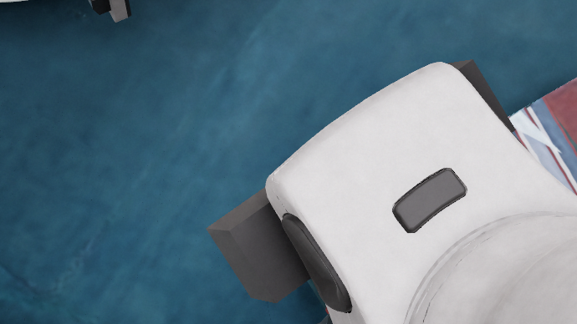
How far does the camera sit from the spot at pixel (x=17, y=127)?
approximately 758 millimetres
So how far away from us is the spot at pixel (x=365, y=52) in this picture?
approximately 774 millimetres
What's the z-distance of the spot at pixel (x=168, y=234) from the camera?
approximately 748 millimetres
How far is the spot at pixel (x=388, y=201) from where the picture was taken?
approximately 488 millimetres
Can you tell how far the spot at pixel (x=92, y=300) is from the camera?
approximately 739 millimetres
